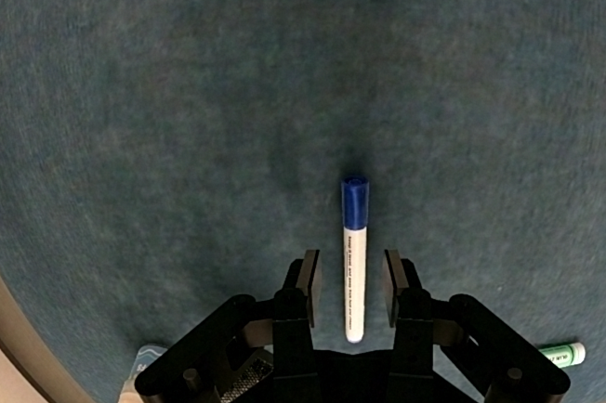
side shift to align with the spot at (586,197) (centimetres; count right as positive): 19
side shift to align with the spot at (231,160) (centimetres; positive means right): -8
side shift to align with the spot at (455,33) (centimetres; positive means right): 6
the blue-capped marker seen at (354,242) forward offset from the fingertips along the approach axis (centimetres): 5
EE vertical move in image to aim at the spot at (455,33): up
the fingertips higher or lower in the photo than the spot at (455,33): lower
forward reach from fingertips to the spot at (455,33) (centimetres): 5
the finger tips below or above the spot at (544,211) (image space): below
